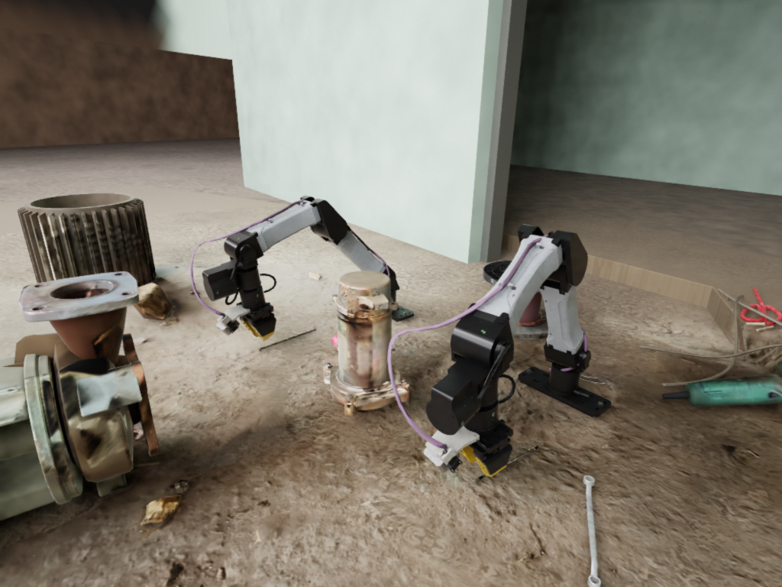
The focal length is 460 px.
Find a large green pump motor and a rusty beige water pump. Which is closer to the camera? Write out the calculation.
Large green pump motor: pixel (46, 416), depth: about 64.1 cm
Rusty beige water pump: pixel (356, 313), depth: about 86.2 cm
Depths: 64.1 < 86.2
Closer: large green pump motor
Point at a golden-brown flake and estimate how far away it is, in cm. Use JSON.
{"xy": [156, 515], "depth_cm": 70.3}
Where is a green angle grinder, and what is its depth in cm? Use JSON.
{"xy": [754, 384], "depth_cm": 97.2}
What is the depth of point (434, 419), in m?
0.664
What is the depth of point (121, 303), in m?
0.666
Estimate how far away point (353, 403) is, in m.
0.894
